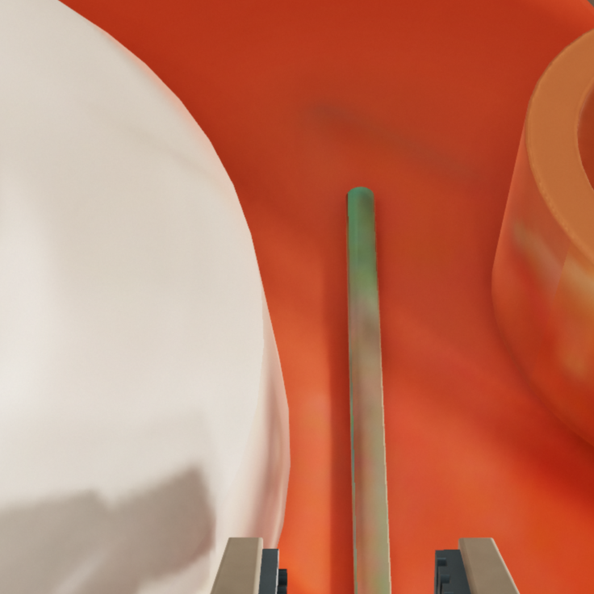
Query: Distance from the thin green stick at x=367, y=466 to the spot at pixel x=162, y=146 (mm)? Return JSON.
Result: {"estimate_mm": 70}
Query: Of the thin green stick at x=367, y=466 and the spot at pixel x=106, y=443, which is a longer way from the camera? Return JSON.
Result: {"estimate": "thin green stick at x=367, y=466"}
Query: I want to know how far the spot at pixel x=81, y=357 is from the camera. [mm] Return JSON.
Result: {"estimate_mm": 178}
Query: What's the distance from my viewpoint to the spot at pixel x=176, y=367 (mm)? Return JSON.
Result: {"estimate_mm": 181}
